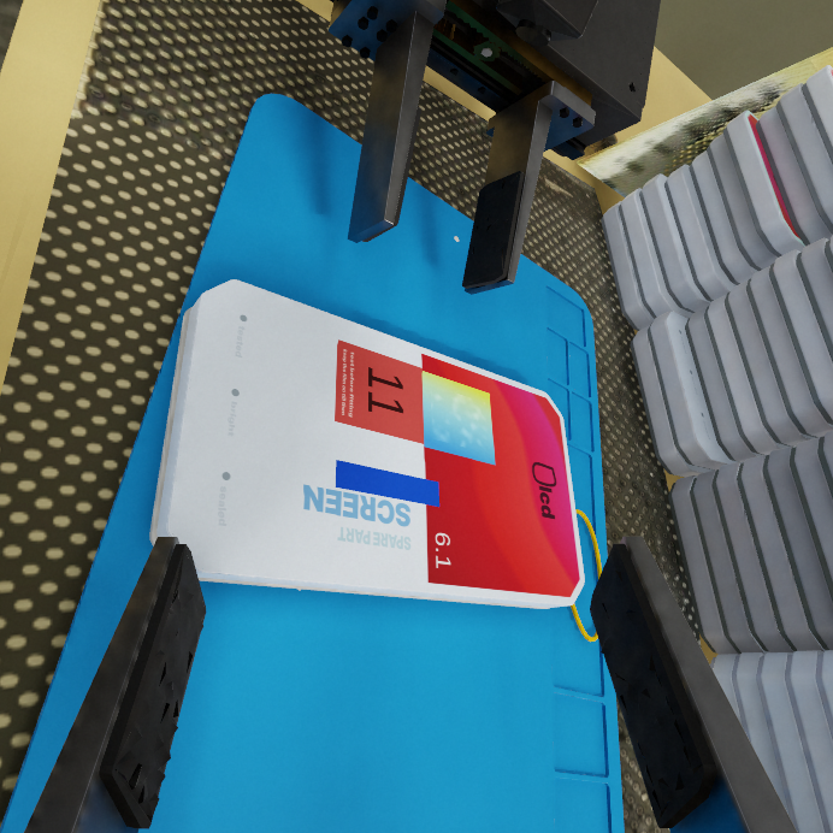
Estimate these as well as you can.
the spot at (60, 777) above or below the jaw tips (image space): below
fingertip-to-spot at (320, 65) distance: 0.25m
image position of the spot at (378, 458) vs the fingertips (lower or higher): higher
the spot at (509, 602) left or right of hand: right
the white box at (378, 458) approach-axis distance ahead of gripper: 0.07m
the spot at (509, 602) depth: 0.22m
